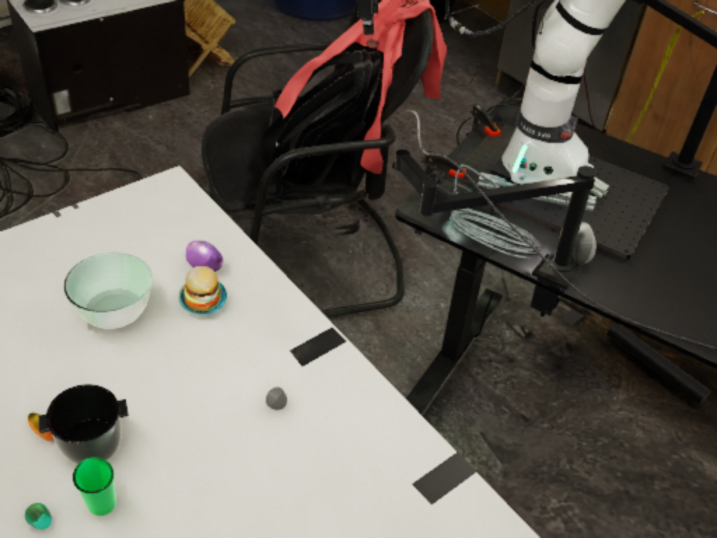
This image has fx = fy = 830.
In terms of distance to the camera, which is greater: the coral pink cloth at (392, 25) or the pale green bowl at (114, 300)?
The coral pink cloth
Estimate how far from the lens the spot at pixel (189, 334) is. Give it in m. A rough figure will do.
Roughly 1.6 m
Along the optical axis, what's the offset from the green cup at (100, 499) to the purple toy vegetable at (202, 258) in m? A rough figure will do.
Roughly 0.4 m
What's the as-the-crow-flies distance from the black cooking pot at (87, 405) to the purple toy vegetable at (202, 258) in m? A rough figure will do.
Roughly 0.4 m
Find the depth of the black cooking pot at (87, 405). Give it in m. A rough figure will do.
Roughly 1.4 m
Tell me the distance between the camera and the spot at pixel (55, 79). Give it in m. A rough figure will do.
Roughly 3.2 m
How far away from the viewer does the spot at pixel (195, 313) sit in m? A rough figure will do.
Roughly 1.6 m
which is nearer, the spot at pixel (126, 133) or the spot at pixel (178, 208)
The spot at pixel (178, 208)
